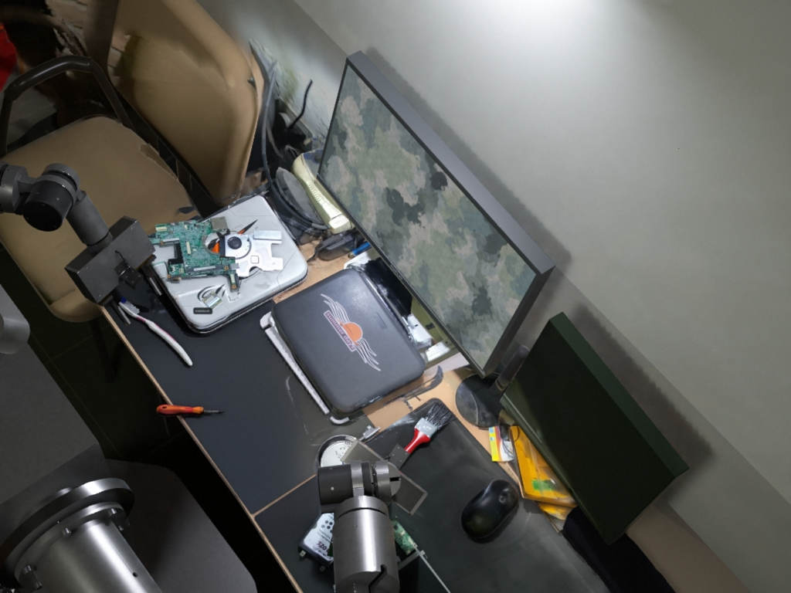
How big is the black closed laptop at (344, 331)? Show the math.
Real span ~ 26.6 cm
Edges: (312, 284), (388, 395)
Span in the image = sqrt((388 - 312)**2 + (395 - 284)**2) = 135 px
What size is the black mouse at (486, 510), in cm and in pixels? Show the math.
Real span ~ 12.3 cm
Edges: (465, 532), (513, 484)
Span in the image = sqrt((513 - 465)**2 + (532 - 484)**2) = 68 px
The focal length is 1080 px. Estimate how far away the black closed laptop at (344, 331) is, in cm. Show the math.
Distance = focal length * real span / span in the image = 1080 * 26.6 / 135 = 212.8 cm
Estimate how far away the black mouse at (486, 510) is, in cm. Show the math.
Distance = focal length * real span / span in the image = 1080 * 12.3 / 68 = 195.4 cm
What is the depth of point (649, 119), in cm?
144.3
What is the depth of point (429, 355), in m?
2.015
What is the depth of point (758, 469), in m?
1.673
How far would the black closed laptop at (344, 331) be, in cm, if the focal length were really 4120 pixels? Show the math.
Distance = focal length * real span / span in the image = 4120 * 26.6 / 135 = 811.8 cm
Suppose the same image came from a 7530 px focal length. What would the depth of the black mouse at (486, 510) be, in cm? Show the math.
Distance = focal length * real span / span in the image = 7530 * 12.3 / 68 = 1362.0 cm
